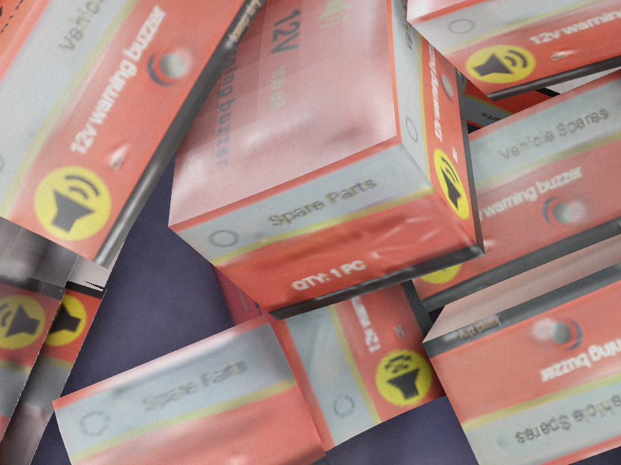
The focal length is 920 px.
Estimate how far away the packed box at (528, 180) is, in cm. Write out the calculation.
True span ~ 4.1 cm
Opposite edges: (503, 118), (560, 256)
Span in pixels = sqrt((560 - 503)**2 + (256 - 118)**2) = 149 px
Distance from the camera = focal length * true span / span in pixels = 920 * 4.1 / 149 = 25.3 cm
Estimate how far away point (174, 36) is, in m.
0.201
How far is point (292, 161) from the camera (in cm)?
18.7
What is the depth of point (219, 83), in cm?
21.5
